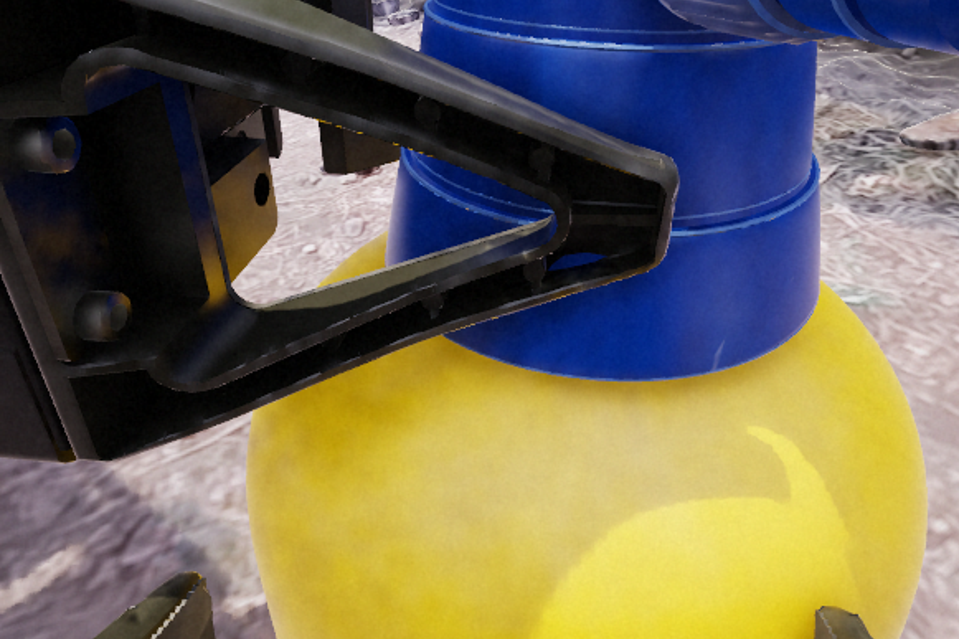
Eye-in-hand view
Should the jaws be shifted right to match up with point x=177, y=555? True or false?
false
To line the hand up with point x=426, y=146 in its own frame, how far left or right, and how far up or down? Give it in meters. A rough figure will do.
0.01m to the left, then 0.07m up
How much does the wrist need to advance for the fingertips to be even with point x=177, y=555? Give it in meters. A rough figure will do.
0.14m
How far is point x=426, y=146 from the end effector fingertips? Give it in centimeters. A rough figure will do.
7cm
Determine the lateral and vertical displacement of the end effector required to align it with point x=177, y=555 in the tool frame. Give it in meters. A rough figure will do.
0.15m to the left, then 0.15m down
